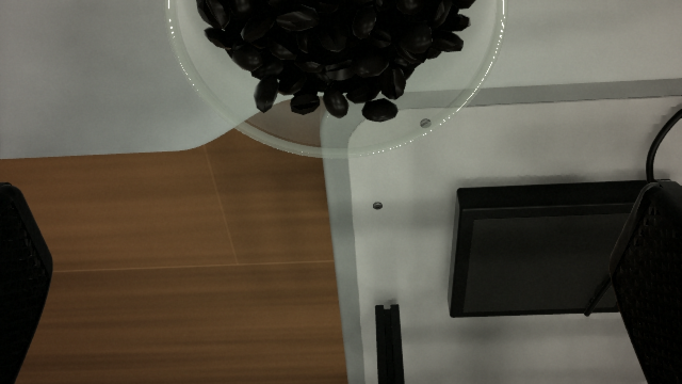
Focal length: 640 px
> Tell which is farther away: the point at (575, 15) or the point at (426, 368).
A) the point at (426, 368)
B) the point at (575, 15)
A
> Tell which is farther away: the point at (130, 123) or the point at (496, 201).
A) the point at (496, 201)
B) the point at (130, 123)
A
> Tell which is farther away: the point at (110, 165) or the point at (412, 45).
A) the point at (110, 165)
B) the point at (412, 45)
A
